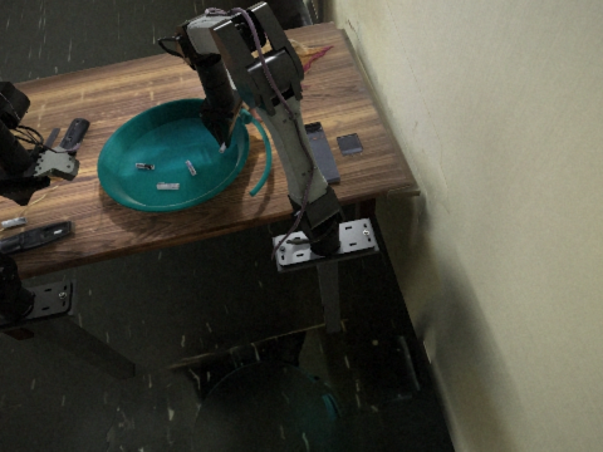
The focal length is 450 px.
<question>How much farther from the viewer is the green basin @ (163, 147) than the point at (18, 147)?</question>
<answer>Around 26.8 centimeters</answer>
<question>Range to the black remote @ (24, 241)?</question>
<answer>Around 101.5 centimeters</answer>
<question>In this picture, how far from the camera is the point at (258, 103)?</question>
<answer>Around 67.2 centimeters</answer>
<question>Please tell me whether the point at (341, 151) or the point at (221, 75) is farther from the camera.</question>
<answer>The point at (341, 151)</answer>
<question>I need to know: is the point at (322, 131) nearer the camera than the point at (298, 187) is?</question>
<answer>No</answer>
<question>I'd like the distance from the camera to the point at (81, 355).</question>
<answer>Around 113.8 centimeters</answer>
